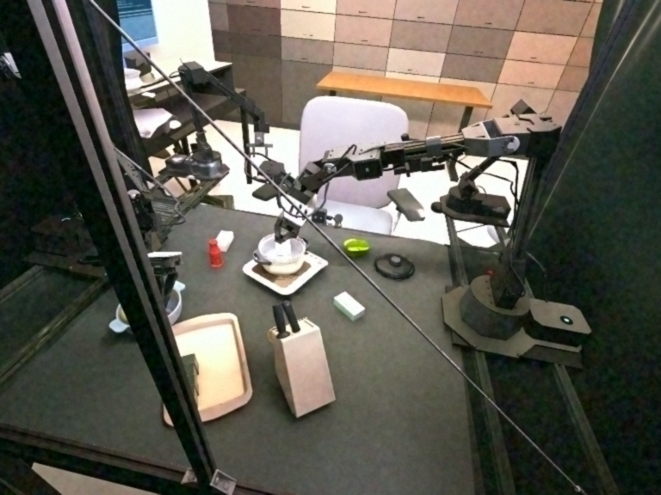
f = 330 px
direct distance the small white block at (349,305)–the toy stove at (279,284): 17.1 centimetres.
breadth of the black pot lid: 11.3 centimetres.
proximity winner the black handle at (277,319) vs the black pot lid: The black handle.
